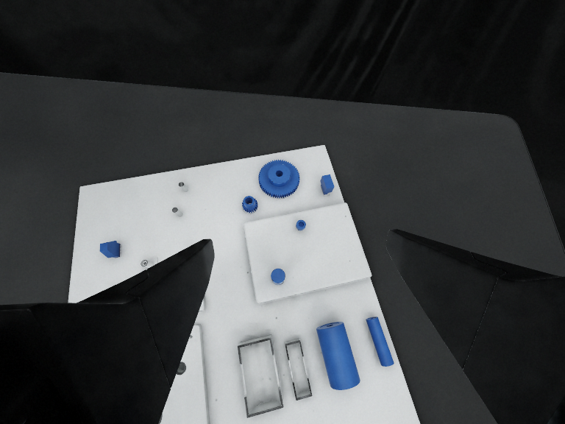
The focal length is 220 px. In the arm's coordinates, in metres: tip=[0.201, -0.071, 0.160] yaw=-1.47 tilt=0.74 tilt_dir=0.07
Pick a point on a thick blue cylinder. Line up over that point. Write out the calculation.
Thick blue cylinder: pixel (339, 347)
Where the gripper would land: (286, 275)
Error right in the image ~ 0.052 m
Error up in the image ~ -0.079 m
Image right, in the arm's axes = (cos(yaw), sin(yaw)) = (cos(-1.47), sin(-1.47)) = (0.101, -0.995)
Image up, in the arm's axes = (-sin(yaw), cos(yaw)) = (0.995, 0.101)
Move = error right * image right + error up * image up = 0.052 * (0.101, -0.995) + (-0.079) * (0.995, 0.101) = (-0.073, -0.060) m
Goal = tip + move = (0.201, -0.071) + (-0.073, -0.060) = (0.128, -0.131) m
Length of the move = sqrt((-0.073)**2 + (-0.060)**2) = 0.094 m
Already lined up (within 0.02 m)? 0.094 >= 0.02, so no
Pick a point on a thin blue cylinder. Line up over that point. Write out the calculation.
Thin blue cylinder: pixel (375, 322)
Where the gripper would land: (286, 275)
Error right in the image ~ 0.104 m
Error up in the image ~ -0.060 m
Image right, in the arm's axes = (cos(yaw), sin(yaw)) = (cos(-1.47), sin(-1.47)) = (0.101, -0.995)
Image up, in the arm's axes = (-sin(yaw), cos(yaw)) = (0.995, 0.101)
Move = error right * image right + error up * image up = 0.104 * (0.101, -0.995) + (-0.060) * (0.995, 0.101) = (-0.049, -0.110) m
Goal = tip + move = (0.201, -0.071) + (-0.049, -0.110) = (0.152, -0.181) m
Length of the move = sqrt((-0.049)**2 + (-0.110)**2) = 0.120 m
Already lined up (within 0.02 m)? 0.120 >= 0.02, so no
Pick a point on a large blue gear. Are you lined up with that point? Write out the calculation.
Large blue gear: pixel (273, 183)
Where the gripper would land: (286, 275)
Error right in the image ~ -0.011 m
Error up in the image ~ 0.131 m
Image right, in the arm's axes = (cos(yaw), sin(yaw)) = (cos(-1.47), sin(-1.47)) = (0.101, -0.995)
Image up, in the arm's axes = (-sin(yaw), cos(yaw)) = (0.995, 0.101)
Move = error right * image right + error up * image up = -0.011 * (0.101, -0.995) + 0.131 * (0.995, 0.101) = (0.129, 0.024) m
Goal = tip + move = (0.201, -0.071) + (0.129, 0.024) = (0.330, -0.047) m
Length of the move = sqrt(0.129**2 + 0.024**2) = 0.131 m
Lined up (within 0.02 m)? 0.131 >= 0.02, so no
